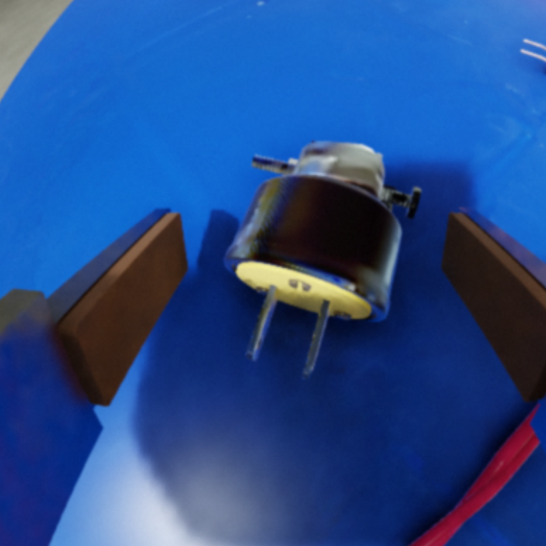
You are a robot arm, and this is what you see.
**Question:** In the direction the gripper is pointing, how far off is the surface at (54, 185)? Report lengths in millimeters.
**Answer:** Approximately 34 mm

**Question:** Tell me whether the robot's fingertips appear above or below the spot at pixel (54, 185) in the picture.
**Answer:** Below

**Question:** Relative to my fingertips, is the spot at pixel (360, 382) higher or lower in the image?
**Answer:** Lower

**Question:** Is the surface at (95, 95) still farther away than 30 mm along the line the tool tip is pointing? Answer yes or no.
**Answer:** Yes

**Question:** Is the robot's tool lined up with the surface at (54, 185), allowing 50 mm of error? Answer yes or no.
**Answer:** No

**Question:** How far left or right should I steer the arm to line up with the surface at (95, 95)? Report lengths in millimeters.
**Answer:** 93 mm left

